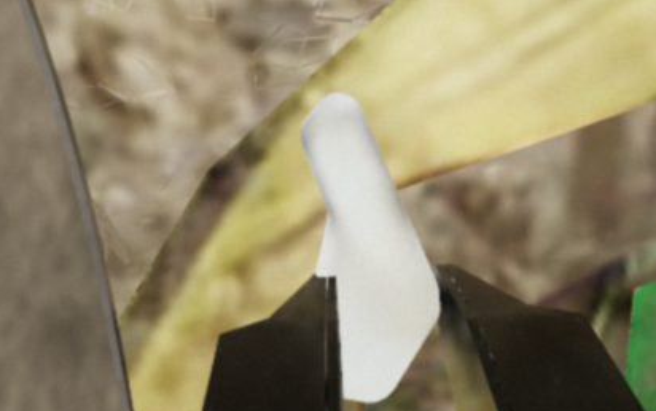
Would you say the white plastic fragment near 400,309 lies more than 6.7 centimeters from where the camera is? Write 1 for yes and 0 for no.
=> 1
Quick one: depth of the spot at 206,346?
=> Looking through the camera, the spot at 206,346 is about 19.9 centimeters away.
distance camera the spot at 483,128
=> The estimated depth of the spot at 483,128 from the camera is 19.0 centimeters.
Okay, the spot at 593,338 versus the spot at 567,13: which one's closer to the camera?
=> Measured from the camera, the closer of the spot at 593,338 and the spot at 567,13 is the spot at 593,338.
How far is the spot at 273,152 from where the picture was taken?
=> From the lens, the spot at 273,152 is about 19.1 centimeters away.
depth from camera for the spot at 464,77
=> The spot at 464,77 has a depth from the camera of 18.8 centimeters.
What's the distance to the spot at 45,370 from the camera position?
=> The z-distance from the camera to the spot at 45,370 is 19.1 centimeters.
